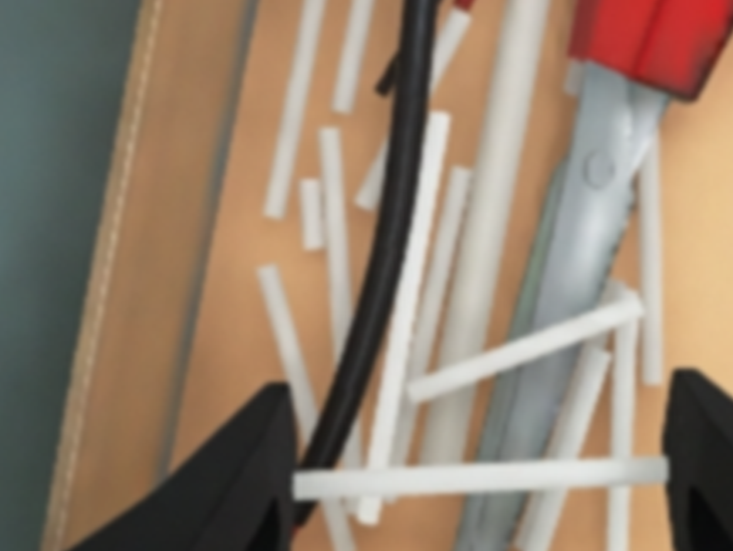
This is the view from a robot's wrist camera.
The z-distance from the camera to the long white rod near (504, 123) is 162 millimetres.
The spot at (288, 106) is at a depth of 168 millimetres.
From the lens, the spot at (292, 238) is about 173 millimetres away.
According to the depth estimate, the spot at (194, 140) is 147 millimetres from the camera.
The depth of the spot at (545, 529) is 166 millimetres.
